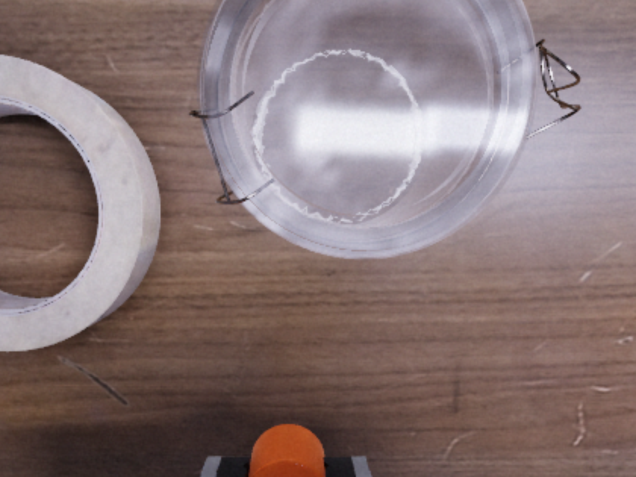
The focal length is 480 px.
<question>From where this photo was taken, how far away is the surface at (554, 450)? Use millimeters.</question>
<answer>The camera is 220 mm from the surface at (554, 450).</answer>
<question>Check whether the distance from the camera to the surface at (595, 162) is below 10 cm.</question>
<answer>No</answer>
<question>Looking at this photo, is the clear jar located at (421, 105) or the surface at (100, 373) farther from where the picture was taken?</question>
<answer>The more distant is the surface at (100, 373).</answer>
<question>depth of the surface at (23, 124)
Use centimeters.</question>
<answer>About 20.1 cm.</answer>
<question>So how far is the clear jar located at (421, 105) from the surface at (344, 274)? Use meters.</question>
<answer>That's roughly 0.105 m.</answer>
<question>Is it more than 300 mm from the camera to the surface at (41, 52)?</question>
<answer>No</answer>
